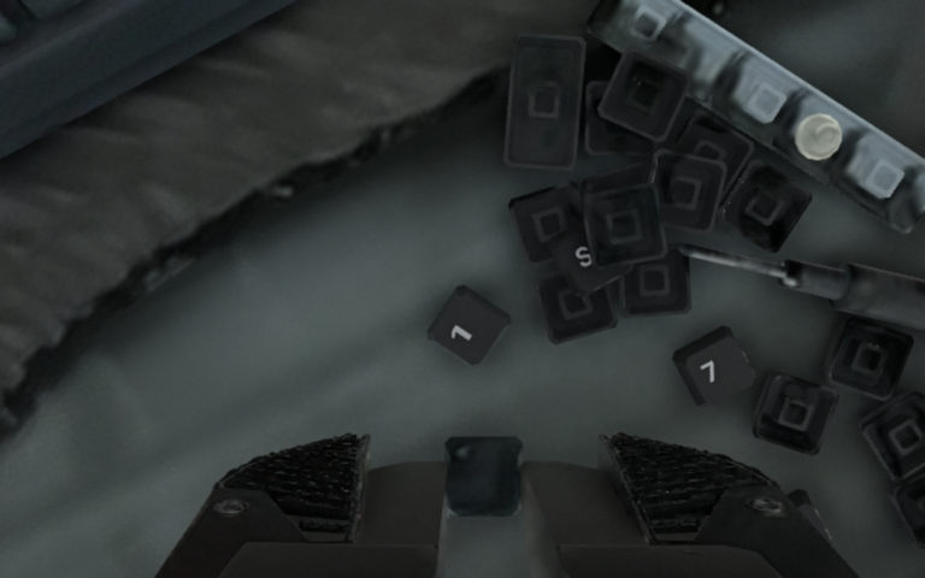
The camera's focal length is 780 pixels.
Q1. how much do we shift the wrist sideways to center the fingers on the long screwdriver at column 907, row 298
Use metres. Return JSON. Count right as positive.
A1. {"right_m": 0.099}

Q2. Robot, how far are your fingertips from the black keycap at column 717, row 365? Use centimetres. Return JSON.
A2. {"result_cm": 6.6}

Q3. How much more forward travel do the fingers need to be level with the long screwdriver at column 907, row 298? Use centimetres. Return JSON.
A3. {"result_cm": 1.5}

